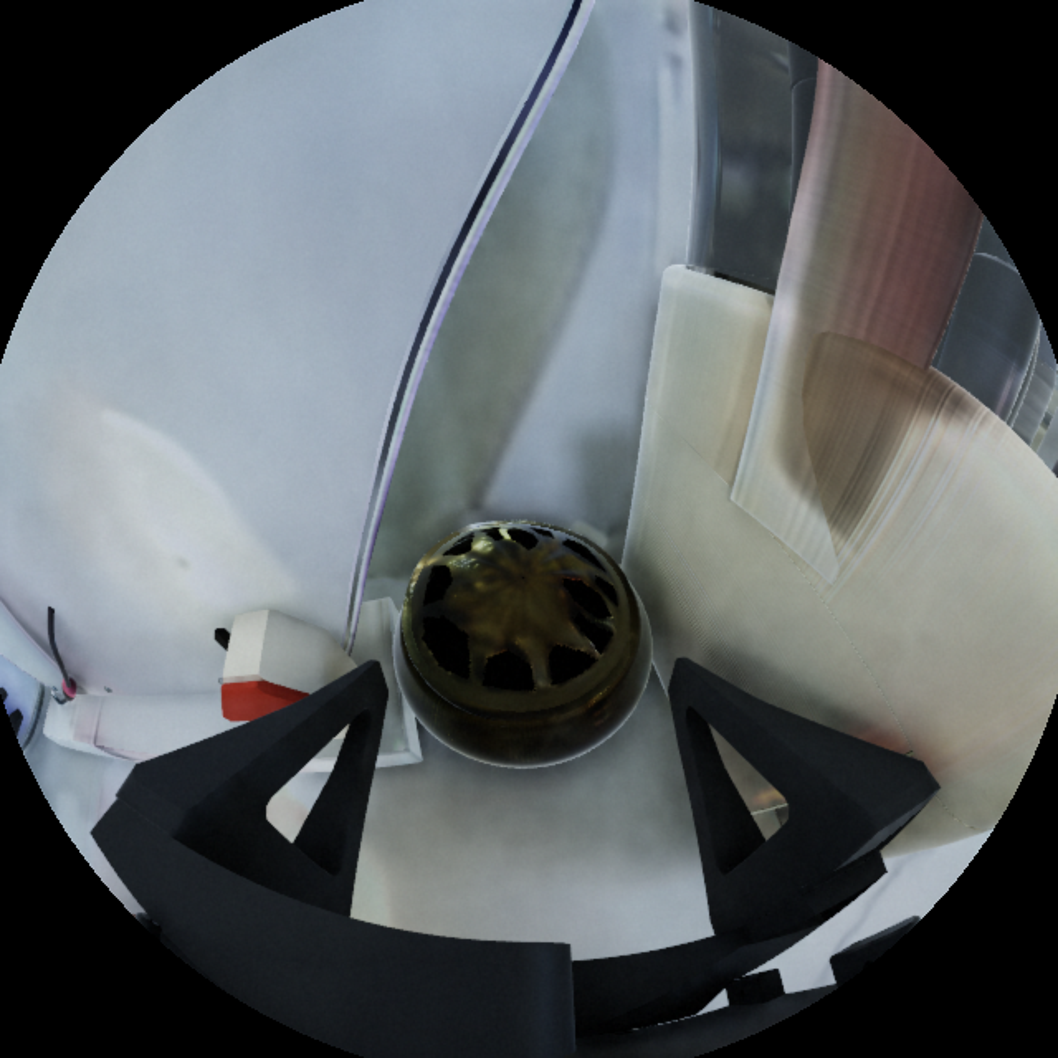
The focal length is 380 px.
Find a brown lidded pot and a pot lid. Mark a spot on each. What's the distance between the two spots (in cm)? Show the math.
Brown lidded pot: at (609, 718), depth ~ 10.7 cm
Pot lid: at (478, 602), depth ~ 11.1 cm
Difference across the image ~ 5.4 cm
Depth difference = 11.1 - 10.7 = 0.4 cm
Straight-line distance = sqrt(difference across the image**2 + depth difference**2) = sqrt(5.4**2 + 0.4**2) = 5.4 cm
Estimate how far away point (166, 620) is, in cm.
8.9
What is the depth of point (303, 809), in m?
0.110
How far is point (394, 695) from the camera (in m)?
0.134
